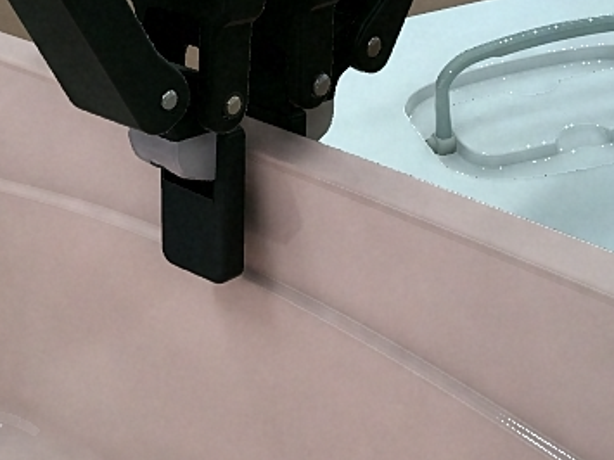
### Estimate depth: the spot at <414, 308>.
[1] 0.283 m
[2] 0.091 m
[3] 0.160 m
1

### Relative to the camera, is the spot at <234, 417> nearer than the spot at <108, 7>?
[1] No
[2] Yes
1

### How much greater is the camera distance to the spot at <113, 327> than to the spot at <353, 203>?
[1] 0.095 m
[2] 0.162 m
1

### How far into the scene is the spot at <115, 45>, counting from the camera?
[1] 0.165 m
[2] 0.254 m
2

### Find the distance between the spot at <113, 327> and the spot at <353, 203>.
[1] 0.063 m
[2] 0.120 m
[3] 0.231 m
2

